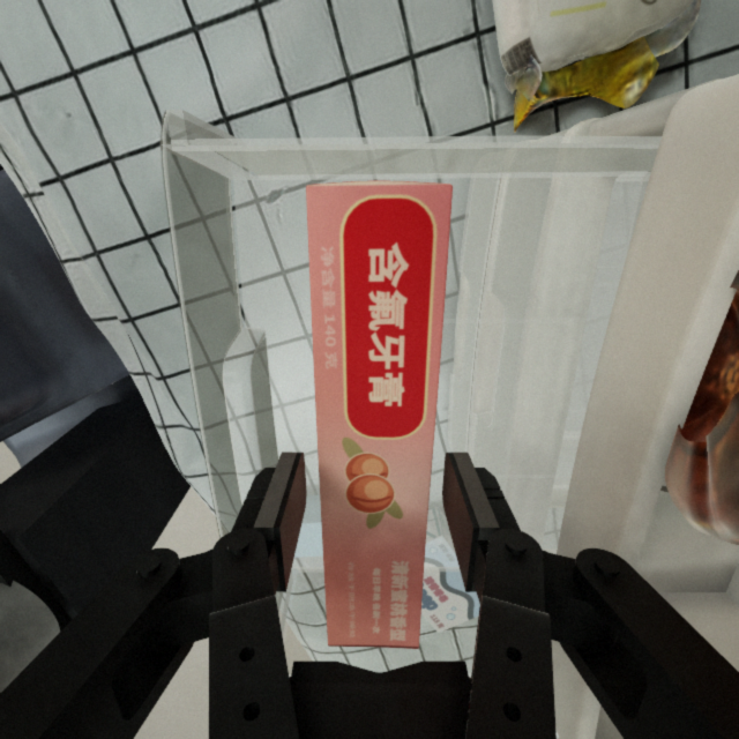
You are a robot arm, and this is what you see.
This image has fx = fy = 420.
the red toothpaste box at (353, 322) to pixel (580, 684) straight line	137mm
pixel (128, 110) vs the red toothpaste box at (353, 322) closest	the red toothpaste box at (353, 322)
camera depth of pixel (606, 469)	116mm
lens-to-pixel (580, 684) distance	136mm
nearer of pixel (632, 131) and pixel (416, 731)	pixel (416, 731)
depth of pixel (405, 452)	139mm
